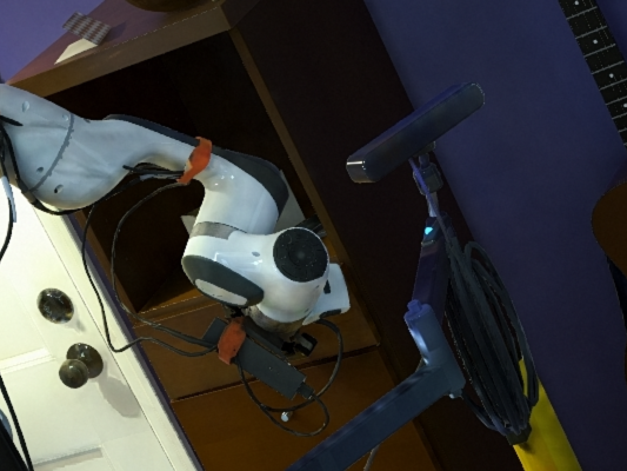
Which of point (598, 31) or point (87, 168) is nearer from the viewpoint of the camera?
point (87, 168)

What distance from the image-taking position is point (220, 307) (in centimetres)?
274.8

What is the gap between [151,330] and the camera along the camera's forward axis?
280.6 cm

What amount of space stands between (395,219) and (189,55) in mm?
458

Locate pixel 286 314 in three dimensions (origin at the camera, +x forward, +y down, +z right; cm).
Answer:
(248.8, 10.0, -3.4)

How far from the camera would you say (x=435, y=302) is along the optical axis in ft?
6.043

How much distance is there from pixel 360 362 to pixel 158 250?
39.0 centimetres

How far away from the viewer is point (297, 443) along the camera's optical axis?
281.0 centimetres

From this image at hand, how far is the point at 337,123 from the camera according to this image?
8.961 ft

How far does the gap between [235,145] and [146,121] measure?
2.218ft

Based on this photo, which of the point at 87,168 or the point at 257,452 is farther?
the point at 257,452

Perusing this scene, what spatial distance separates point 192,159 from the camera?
243.7 centimetres

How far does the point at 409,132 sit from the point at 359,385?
811mm

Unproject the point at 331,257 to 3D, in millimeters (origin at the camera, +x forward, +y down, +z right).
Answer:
(2670, 29, 24)

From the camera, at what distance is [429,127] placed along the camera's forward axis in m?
1.991

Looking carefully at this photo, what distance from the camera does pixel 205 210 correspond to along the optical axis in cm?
245.7
